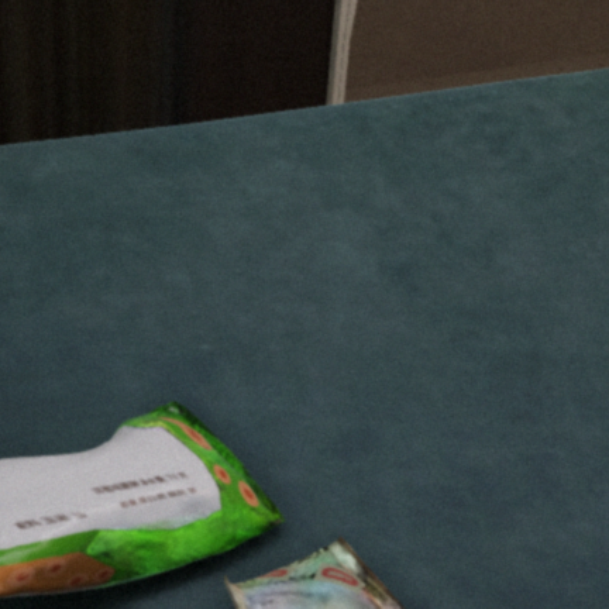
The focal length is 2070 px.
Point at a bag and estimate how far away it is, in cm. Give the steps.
Position in the image: (50, 527)
Edge pixels: (80, 452), (120, 583)
Size in pixels = √((120 - 80)² + (583 - 452)²) = 137 px
Actual size ≈ 7.0 cm
Distance = focal length × actual size / size in pixels = 2070 × 7.0 / 137 = 105.8 cm
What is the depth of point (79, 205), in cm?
127.0
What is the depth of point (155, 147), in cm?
130.9
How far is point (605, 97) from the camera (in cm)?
135.5
